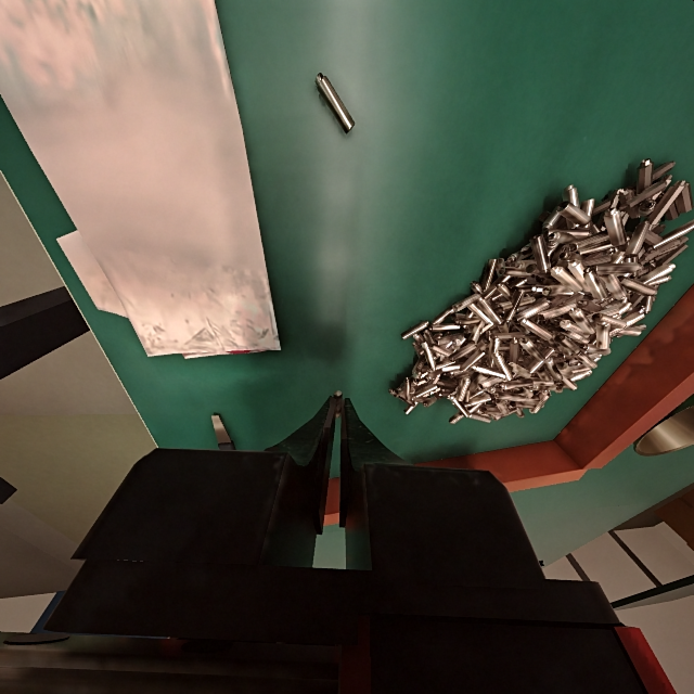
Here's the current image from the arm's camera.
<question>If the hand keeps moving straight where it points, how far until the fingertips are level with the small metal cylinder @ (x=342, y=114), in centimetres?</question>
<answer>Still 6.1 cm.</answer>
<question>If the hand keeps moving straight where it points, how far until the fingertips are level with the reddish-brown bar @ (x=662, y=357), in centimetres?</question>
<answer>Still 5.8 cm.</answer>
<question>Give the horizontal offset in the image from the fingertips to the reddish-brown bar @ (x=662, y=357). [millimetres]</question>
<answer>Probably 268 mm to the right.</answer>
